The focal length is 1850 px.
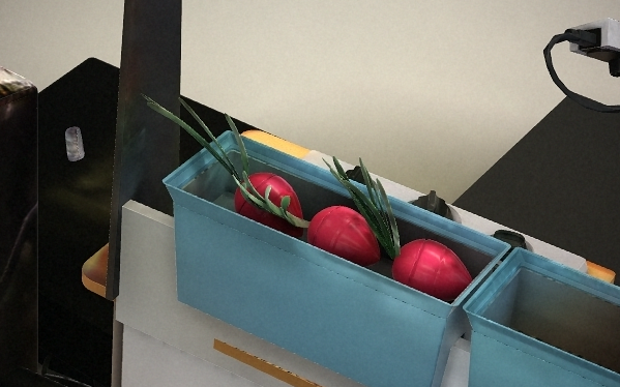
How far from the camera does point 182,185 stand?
1.471 meters

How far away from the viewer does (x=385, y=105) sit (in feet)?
9.659

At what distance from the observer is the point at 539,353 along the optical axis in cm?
134.2

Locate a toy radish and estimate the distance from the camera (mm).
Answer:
(423,275), 1407 mm

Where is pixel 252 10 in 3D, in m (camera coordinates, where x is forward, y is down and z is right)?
(3.147, -0.311, -0.099)

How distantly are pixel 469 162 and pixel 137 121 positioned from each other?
4.513ft

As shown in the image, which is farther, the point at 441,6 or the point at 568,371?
the point at 441,6

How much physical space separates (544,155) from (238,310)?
1.307 metres

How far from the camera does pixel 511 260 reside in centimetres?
141.8

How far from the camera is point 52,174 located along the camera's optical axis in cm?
254.2

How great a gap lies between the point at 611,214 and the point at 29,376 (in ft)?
2.907

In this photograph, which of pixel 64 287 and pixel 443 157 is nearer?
pixel 64 287

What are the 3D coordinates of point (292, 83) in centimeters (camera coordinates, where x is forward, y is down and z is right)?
(297.2, -17.7, -2.8)

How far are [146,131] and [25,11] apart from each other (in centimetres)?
160.1

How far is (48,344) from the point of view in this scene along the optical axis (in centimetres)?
237.3

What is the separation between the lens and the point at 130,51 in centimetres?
146.0

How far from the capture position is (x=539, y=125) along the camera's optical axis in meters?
2.788

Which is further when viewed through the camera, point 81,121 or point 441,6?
point 441,6
